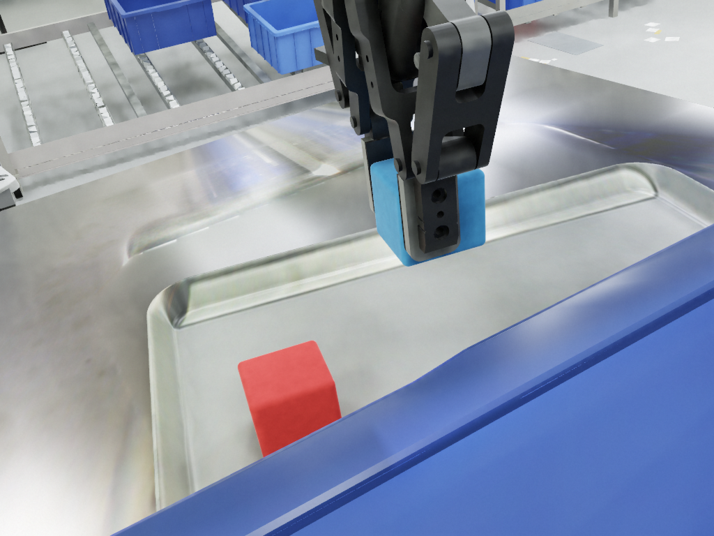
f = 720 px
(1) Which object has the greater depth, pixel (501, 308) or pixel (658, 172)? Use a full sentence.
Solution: Out of pixel (501, 308) and pixel (658, 172), the one further from the camera is pixel (658, 172).
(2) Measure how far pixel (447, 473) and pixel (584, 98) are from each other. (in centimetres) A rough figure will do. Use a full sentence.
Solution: As the crow flies, pixel (447, 473) to pixel (584, 98) is 59 centimeters.
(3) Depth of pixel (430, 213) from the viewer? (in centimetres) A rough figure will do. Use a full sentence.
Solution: Pixel (430, 213) is at a depth of 27 centimeters.
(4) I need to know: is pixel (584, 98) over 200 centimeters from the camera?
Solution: No
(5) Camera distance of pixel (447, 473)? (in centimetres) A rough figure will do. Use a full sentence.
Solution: The range from the camera to pixel (447, 473) is 14 centimeters.
